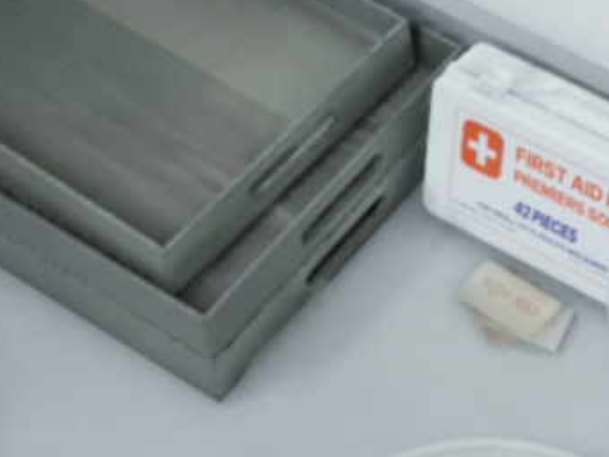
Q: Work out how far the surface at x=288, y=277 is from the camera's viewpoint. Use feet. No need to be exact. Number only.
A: 6
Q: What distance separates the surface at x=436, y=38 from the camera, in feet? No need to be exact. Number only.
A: 6
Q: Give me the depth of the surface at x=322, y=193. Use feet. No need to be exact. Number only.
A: 6
